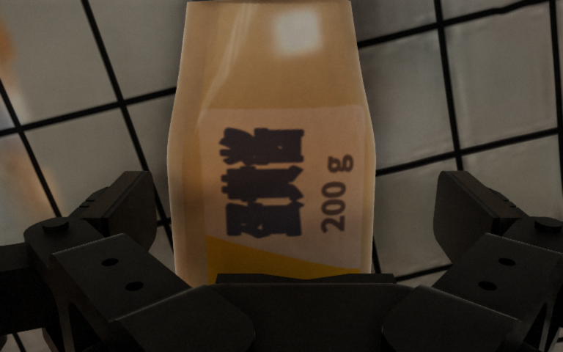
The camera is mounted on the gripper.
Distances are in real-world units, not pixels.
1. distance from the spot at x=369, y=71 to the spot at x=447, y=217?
~2.4 inches
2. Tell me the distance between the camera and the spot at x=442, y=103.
Approximately 6.7 inches.
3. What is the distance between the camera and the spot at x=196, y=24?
5.0 inches or so.
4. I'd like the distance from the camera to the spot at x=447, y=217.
Somewhere near 5.2 inches.
